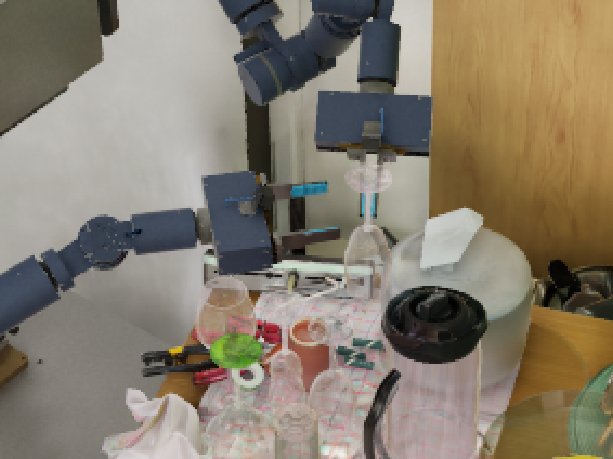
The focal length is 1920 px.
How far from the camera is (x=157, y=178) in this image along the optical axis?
11.859 ft

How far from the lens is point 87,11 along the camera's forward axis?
2.831 m

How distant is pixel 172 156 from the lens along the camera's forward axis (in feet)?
11.701

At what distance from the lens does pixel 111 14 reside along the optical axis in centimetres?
287.8

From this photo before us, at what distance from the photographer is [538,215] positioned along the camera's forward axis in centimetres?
351.9

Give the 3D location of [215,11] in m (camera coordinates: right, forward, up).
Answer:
(-0.157, 3.315, 0.375)

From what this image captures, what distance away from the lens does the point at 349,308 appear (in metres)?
3.043

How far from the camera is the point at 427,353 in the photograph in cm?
260.9

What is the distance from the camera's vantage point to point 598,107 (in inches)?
130.70

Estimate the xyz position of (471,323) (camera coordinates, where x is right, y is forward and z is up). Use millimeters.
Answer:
(228, 2649, -131)

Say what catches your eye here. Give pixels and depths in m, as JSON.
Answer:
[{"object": "clear blender jug", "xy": [442, 401], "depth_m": 2.672}, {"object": "clear stem glass", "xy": [371, 271], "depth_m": 2.693}]
